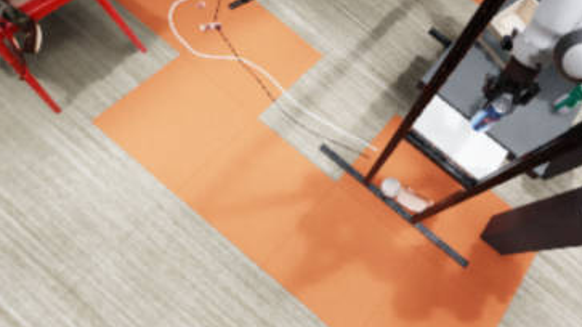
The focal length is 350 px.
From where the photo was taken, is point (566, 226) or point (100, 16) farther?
point (100, 16)

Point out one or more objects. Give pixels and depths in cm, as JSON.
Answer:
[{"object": "blue can", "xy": [502, 101], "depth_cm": 79.4}, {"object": "green can", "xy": [581, 95], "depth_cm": 91.2}]

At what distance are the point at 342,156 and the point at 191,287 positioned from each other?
0.852 meters

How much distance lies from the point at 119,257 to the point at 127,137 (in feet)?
1.710

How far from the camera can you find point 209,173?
172.5 centimetres

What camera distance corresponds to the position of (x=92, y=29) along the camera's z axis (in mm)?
1960

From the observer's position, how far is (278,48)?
1922mm

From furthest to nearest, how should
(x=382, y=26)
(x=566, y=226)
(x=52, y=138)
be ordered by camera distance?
1. (x=382, y=26)
2. (x=52, y=138)
3. (x=566, y=226)

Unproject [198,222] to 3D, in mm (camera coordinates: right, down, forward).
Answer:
(-372, 249, 1661)

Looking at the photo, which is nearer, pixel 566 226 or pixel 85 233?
pixel 566 226

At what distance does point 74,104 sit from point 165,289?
3.036 feet

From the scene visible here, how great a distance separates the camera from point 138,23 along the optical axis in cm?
197.2

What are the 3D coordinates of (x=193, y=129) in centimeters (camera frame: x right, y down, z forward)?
(-42.4, -16.4, 179.3)

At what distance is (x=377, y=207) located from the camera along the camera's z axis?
165.0 cm

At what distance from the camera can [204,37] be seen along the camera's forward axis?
1.945 metres

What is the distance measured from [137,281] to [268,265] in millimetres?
504

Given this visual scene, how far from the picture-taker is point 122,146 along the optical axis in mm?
1774

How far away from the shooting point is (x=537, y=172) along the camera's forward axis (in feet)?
3.154
